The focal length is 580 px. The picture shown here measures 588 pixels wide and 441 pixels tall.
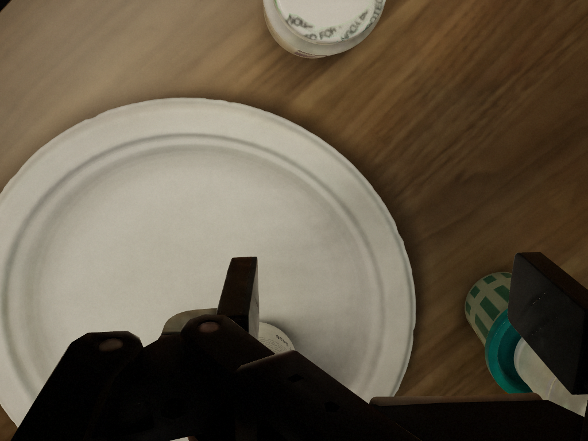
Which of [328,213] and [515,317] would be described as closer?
[515,317]

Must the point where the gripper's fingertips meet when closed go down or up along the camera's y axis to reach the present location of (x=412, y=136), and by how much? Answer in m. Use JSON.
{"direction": "up", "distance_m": 0.058}

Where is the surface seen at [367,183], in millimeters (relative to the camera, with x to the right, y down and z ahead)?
(35, -18, 274)

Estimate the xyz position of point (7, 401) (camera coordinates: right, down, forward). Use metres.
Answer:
(-0.144, 0.091, 0.290)

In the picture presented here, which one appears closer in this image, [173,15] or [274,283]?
[173,15]

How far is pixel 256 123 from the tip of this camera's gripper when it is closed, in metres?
0.12

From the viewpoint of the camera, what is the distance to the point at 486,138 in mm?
291

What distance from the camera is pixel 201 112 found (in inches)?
10.22

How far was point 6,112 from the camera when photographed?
0.28 meters

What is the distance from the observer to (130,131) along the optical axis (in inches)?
10.28

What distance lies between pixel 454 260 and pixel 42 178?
208mm

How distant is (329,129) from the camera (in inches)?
11.28

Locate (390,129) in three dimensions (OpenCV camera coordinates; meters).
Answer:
(0.048, -0.045, 0.288)

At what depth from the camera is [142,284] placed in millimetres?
300

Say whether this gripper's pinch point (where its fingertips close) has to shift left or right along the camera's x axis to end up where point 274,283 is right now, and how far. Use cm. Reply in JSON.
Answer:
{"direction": "left", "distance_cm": 3.6}

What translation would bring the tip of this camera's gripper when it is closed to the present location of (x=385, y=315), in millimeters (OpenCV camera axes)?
(21, 32, 119)

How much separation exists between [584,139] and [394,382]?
0.16 metres

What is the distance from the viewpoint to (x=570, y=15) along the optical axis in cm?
27.8

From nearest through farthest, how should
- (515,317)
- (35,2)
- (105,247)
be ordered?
(515,317) → (35,2) → (105,247)

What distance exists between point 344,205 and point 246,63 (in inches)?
3.25

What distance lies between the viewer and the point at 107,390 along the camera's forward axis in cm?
9.7

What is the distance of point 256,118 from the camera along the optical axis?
262 mm

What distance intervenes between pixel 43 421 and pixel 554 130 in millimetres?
275

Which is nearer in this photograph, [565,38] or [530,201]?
[565,38]

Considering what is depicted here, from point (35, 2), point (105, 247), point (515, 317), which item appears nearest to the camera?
point (515, 317)

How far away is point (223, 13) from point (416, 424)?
0.23 m

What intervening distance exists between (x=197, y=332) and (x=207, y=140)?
0.17 m
